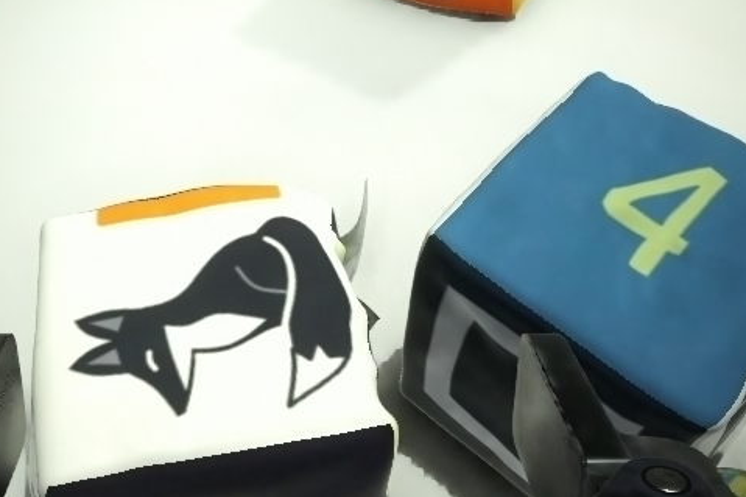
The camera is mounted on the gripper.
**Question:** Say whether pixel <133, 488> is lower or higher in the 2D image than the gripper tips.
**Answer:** Lower.

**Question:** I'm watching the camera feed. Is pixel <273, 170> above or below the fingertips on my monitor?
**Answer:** Above.

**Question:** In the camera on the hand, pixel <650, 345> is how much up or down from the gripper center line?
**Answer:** Down: 1.7 cm.

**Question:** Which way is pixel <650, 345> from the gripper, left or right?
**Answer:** Right.

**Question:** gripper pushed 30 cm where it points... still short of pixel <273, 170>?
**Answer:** No.

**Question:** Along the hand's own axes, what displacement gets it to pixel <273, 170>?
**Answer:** Right: 0.3 cm / down: 3.2 cm / forward: 18.1 cm.

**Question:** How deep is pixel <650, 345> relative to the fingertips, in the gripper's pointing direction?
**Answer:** 2.8 cm.

